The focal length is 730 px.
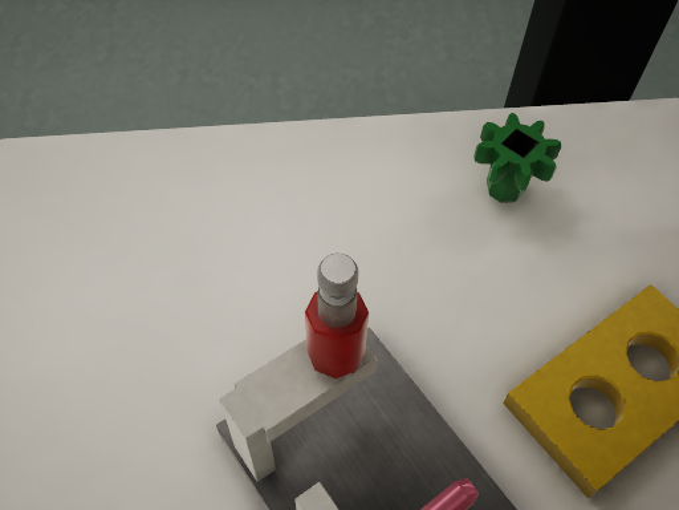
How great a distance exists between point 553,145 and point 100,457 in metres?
0.285

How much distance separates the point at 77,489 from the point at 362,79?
1.299 metres

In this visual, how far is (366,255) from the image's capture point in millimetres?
411

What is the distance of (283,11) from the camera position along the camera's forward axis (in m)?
1.646

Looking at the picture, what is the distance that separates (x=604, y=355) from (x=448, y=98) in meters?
1.205

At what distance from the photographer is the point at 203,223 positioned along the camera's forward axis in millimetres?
421

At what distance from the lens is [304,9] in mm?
1650

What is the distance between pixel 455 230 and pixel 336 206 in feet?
0.233

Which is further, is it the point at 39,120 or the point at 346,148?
the point at 39,120

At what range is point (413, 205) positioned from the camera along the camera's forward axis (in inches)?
16.95

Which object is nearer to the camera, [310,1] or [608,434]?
[608,434]

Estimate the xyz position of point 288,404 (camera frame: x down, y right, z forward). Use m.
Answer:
(0.059, -0.020, 0.286)

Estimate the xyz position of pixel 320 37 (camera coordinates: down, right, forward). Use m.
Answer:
(-0.476, -0.042, 1.600)

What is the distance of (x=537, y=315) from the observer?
39.2 centimetres

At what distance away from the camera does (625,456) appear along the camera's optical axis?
336 millimetres

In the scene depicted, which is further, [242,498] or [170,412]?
[170,412]

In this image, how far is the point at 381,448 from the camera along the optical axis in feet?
1.108
